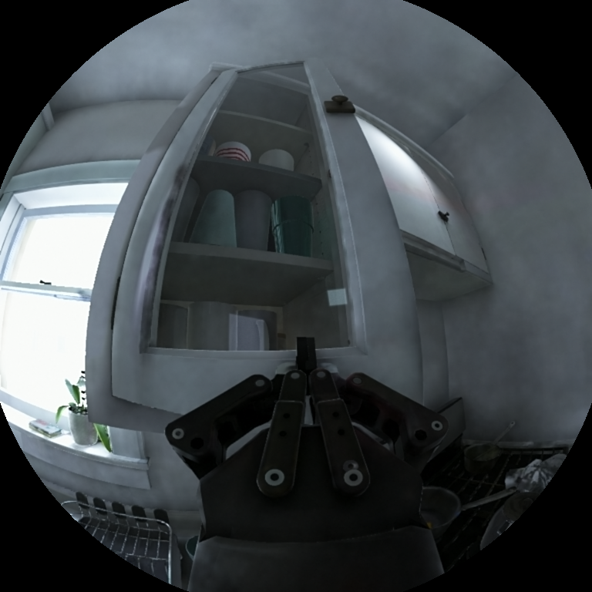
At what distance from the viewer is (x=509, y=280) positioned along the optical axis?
0.62 m

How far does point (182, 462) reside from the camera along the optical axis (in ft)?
1.29

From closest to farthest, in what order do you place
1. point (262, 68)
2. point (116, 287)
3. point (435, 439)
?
point (435, 439) → point (116, 287) → point (262, 68)

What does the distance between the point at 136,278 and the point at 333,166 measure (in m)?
0.25

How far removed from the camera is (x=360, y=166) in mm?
201

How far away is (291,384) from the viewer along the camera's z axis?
0.325 feet

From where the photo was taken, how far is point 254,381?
3.98 inches

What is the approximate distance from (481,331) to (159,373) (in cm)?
116.0

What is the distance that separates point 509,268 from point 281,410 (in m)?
1.11

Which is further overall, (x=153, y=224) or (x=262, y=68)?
(x=262, y=68)

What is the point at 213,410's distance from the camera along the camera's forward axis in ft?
0.26

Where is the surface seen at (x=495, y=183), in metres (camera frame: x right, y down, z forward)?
(0.981, -0.552, 0.640)

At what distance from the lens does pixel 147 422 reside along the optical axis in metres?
0.17

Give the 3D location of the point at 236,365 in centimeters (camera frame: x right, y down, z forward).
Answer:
(-4.6, 5.4, 15.8)

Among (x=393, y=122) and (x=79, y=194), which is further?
(x=393, y=122)

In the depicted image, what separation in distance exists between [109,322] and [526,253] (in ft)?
4.18

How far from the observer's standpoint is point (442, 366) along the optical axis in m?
0.88
